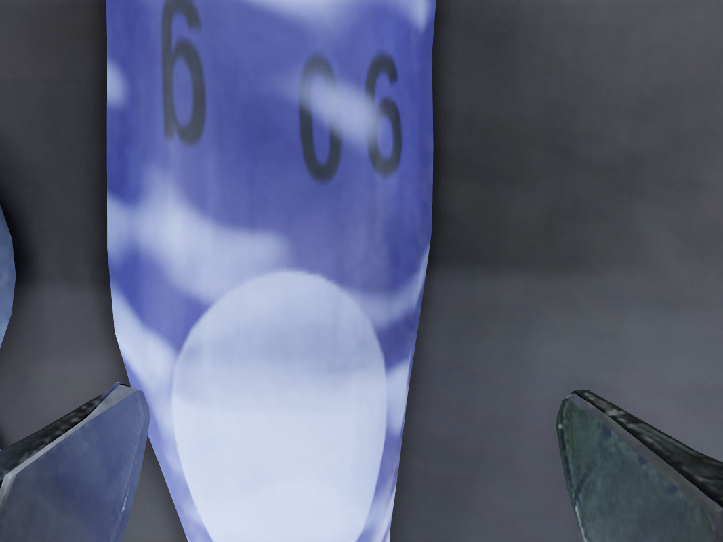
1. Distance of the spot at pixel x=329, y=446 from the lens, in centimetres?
16.0 cm
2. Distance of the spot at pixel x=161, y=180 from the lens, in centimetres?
13.6 cm
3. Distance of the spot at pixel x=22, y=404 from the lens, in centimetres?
18.3 cm
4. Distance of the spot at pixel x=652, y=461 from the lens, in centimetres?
10.4 cm
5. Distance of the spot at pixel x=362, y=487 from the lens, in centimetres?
16.7 cm
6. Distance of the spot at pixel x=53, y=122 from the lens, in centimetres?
16.0 cm
